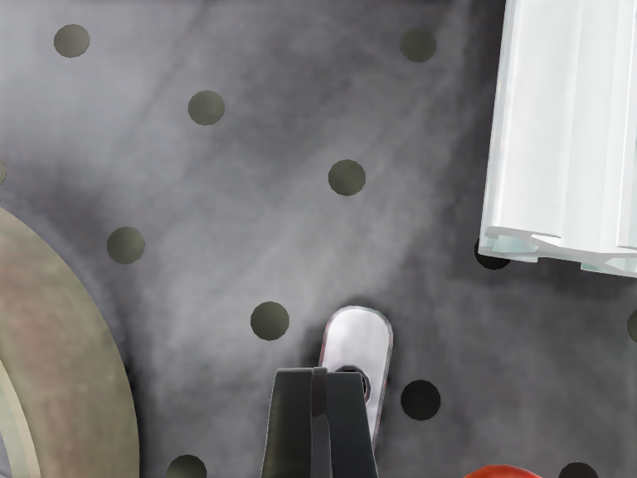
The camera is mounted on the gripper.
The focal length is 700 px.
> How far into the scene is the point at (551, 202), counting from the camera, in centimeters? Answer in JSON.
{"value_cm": 8.4}
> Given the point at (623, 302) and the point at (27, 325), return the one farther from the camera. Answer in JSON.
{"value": "point at (623, 302)"}
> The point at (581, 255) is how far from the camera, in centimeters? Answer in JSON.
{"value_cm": 9.4}
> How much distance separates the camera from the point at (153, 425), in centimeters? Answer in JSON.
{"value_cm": 10.3}
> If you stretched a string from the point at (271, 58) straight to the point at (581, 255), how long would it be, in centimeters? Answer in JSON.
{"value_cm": 5.7}
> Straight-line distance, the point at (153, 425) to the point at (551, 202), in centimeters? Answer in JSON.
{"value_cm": 6.4}
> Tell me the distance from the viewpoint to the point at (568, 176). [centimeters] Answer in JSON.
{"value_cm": 9.2}
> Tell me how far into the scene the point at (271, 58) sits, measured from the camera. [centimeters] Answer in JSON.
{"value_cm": 11.4}
